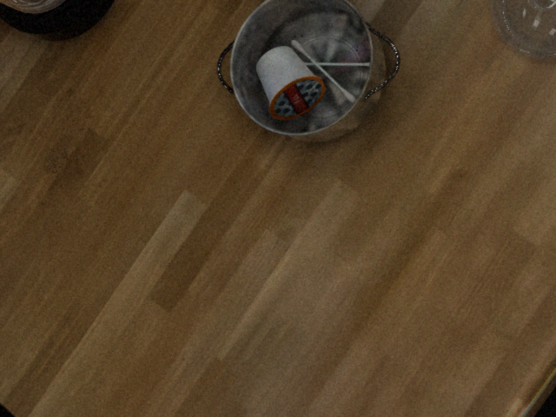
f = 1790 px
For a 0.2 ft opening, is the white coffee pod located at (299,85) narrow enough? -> Yes
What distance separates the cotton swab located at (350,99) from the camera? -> 4.8 ft
